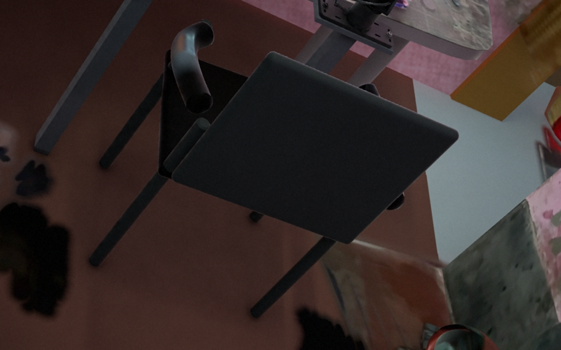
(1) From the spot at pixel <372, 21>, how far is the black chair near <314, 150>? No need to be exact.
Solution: It's about 38 cm.
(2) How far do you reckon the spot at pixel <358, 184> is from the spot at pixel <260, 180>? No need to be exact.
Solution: Straight line: 21 cm.
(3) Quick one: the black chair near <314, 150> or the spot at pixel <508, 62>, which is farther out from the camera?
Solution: The spot at pixel <508, 62> is the farther one.
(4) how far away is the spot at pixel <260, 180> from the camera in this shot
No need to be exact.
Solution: The camera is 254 cm from the spot at pixel <260, 180>.
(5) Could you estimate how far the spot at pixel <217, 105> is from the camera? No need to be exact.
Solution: About 281 cm.
